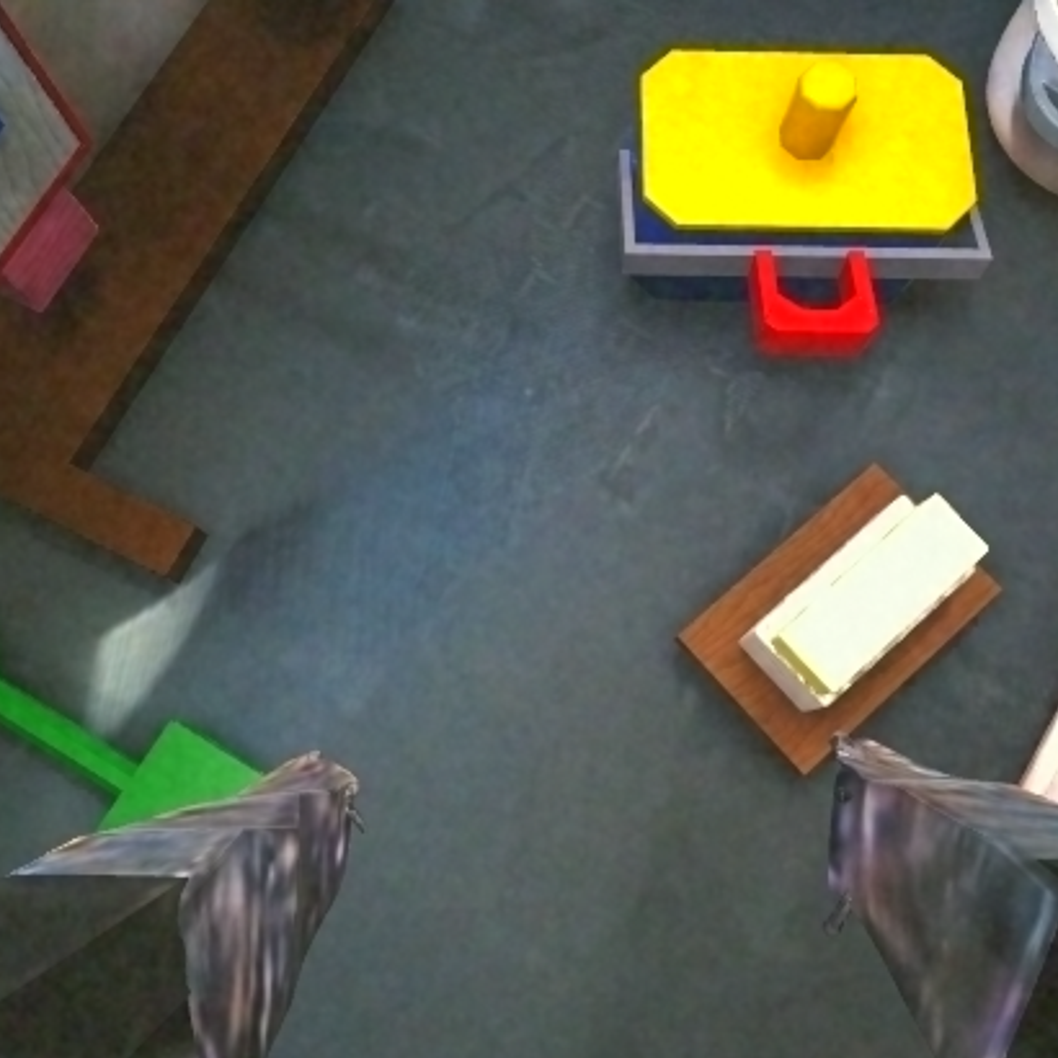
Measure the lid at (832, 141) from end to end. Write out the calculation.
Physical span ≈ 12.2 cm
Edge pixels: (642, 139), (969, 144)
Apparent span = sqrt((969 - 642)^2 + (144 - 139)^2) = 327 px
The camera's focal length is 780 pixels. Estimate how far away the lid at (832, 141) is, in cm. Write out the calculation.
Depth = focal length * physical span / apparent span = 780 * 12.2 / 327 = 29.1 cm
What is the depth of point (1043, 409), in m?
0.32
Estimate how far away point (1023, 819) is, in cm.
5.7
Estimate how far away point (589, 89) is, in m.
0.35
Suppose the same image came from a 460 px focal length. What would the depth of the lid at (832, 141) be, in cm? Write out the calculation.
Depth = focal length * physical span / apparent span = 460 * 12.2 / 327 = 17.2 cm
